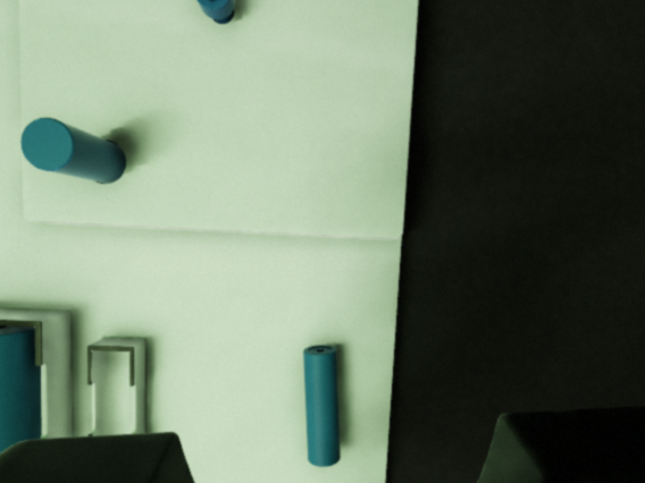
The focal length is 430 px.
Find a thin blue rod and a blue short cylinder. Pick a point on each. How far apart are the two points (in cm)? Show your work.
Thin blue rod: pixel (317, 434), depth: about 18.1 cm
Blue short cylinder: pixel (56, 157), depth: about 13.1 cm
Offset in the image plane: about 13.1 cm
Depth offset = 18.1 - 13.1 = 5.0 cm
Total distance = sqrt(offset in the image plane^2 + depth offset^2) = sqrt(13.1^2 + 5.0^2) = 14.0 cm
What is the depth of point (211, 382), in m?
0.191
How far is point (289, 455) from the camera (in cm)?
19.5
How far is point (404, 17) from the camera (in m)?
0.166
